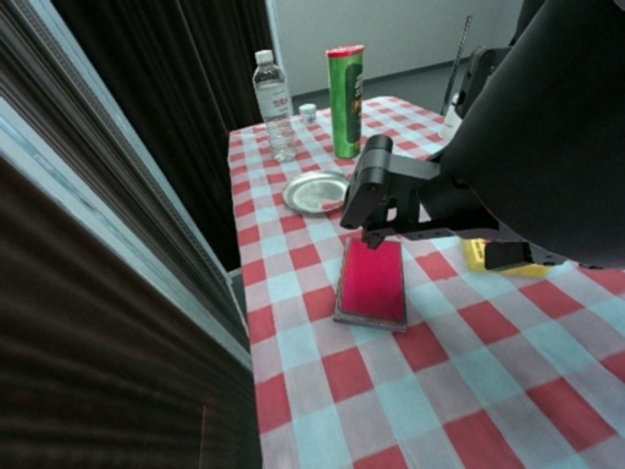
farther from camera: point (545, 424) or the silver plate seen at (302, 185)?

the silver plate seen at (302, 185)

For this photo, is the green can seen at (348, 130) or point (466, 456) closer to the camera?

point (466, 456)

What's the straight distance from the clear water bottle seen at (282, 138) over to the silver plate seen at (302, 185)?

13.2 centimeters

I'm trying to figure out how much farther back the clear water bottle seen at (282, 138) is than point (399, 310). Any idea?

26.5 centimeters

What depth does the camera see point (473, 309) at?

25.1 centimeters

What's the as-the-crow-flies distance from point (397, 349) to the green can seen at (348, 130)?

42.4 centimeters

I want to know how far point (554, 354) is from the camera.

21.1 centimeters

